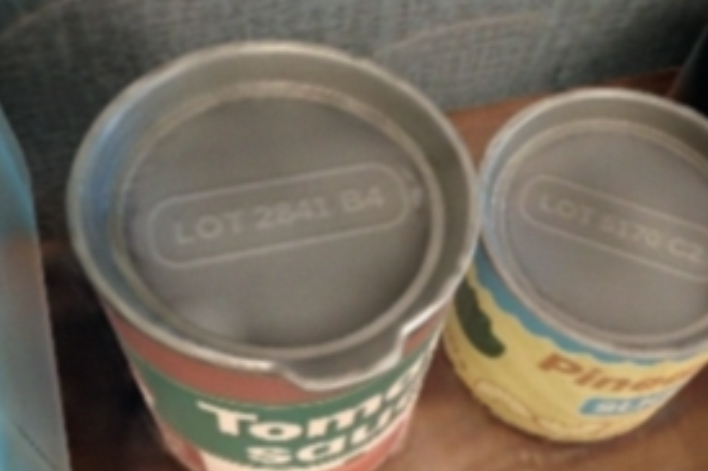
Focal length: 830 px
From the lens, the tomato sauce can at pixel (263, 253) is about 5.5 inches away.
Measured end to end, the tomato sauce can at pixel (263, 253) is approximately 3.6 inches.
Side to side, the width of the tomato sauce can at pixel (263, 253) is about 2.5 inches.
